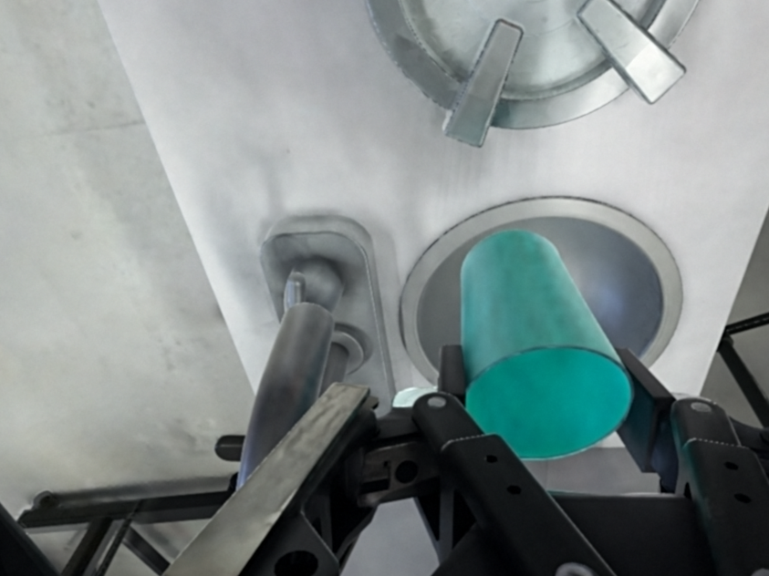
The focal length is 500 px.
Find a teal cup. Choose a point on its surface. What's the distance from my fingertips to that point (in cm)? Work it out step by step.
Where the fingertips would meet: pixel (530, 369), depth ≈ 16.7 cm
Teal cup: pixel (555, 359), depth ≈ 18.0 cm
Forward = object depth − fingertip depth = 18.0 − 16.7 = 1.3 cm
Right of the fingertips ≈ 1.2 cm
Down from the fingertips ≈ -0.2 cm
Straight-line distance = √(forward² + right² + down²) = √(1.3² + 1.2² + (-0.2)²) = 1.8 cm
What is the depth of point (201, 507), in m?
1.126
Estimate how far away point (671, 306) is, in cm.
28.9
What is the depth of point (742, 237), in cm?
26.4
